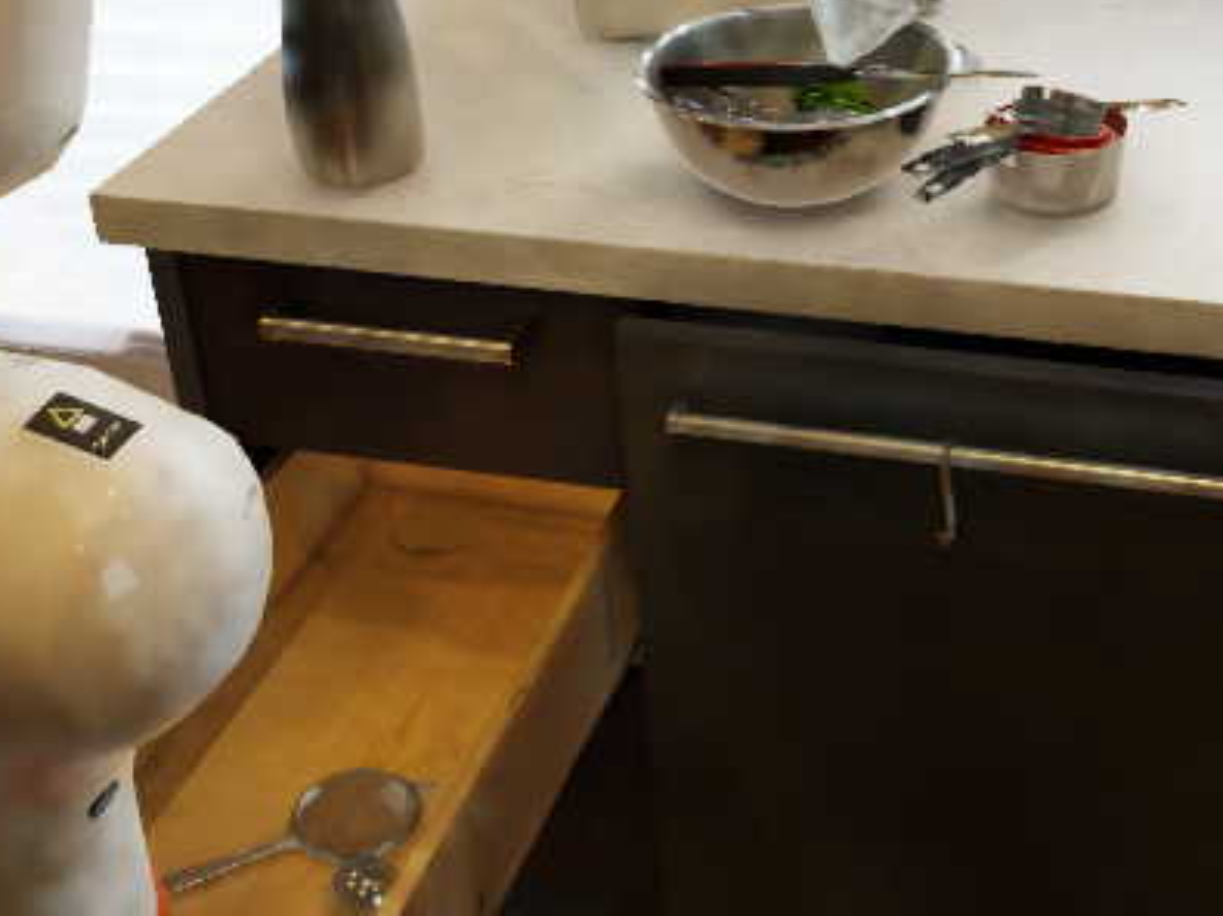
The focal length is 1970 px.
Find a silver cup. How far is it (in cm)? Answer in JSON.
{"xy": [329, 78], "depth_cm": 120.1}
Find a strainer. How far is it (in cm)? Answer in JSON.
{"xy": [360, 809], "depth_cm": 116.8}
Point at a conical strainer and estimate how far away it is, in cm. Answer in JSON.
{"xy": [843, 13], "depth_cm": 120.2}
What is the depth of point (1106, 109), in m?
1.178
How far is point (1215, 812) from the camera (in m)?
1.213
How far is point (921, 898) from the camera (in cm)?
131.5
